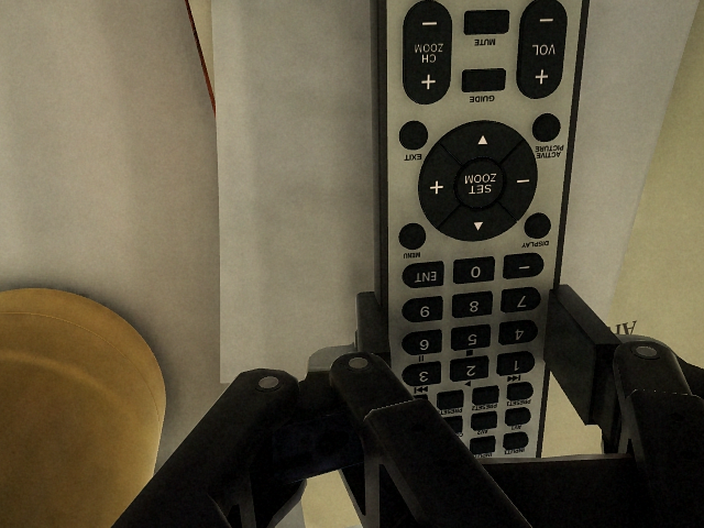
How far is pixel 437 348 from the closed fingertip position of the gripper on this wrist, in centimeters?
1.7

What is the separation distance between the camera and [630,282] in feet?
0.712

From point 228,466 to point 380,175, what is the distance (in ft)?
0.248

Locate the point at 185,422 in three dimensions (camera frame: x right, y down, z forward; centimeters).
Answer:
(-7.1, 6.8, 25.5)

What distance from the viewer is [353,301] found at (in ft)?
0.651

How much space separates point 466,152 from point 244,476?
0.087 metres

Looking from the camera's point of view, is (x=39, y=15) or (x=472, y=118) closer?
(x=472, y=118)

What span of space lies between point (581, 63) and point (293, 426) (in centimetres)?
10.5

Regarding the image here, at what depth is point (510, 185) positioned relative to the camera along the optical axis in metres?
0.147

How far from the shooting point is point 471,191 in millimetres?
146

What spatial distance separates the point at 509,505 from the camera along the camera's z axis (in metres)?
0.079

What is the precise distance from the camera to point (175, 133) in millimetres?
212

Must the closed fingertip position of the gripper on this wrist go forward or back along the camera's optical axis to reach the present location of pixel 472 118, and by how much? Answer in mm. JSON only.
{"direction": "back", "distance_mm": 31}

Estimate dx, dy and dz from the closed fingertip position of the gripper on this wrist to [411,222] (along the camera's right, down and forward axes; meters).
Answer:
(-0.016, -0.025, -0.025)

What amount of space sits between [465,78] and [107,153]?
0.442 feet

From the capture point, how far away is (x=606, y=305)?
21.5 centimetres

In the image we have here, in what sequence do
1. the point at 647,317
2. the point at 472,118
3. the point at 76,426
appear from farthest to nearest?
1. the point at 647,317
2. the point at 76,426
3. the point at 472,118

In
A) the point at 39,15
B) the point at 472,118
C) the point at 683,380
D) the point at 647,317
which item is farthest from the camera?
the point at 647,317

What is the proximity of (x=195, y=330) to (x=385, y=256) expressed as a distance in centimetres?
11.9

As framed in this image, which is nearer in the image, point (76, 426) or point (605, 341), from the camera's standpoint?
point (605, 341)

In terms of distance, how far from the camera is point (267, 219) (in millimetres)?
183

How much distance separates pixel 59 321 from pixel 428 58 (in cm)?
15.1

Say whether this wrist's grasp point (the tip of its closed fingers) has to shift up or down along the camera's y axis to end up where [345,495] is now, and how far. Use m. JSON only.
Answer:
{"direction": "down", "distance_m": 0.075}

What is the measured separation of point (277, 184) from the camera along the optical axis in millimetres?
179

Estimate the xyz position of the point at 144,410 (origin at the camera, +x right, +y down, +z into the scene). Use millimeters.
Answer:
(-72, 51, 208)

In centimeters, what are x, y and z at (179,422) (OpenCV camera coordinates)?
(-7.3, 6.8, 25.5)
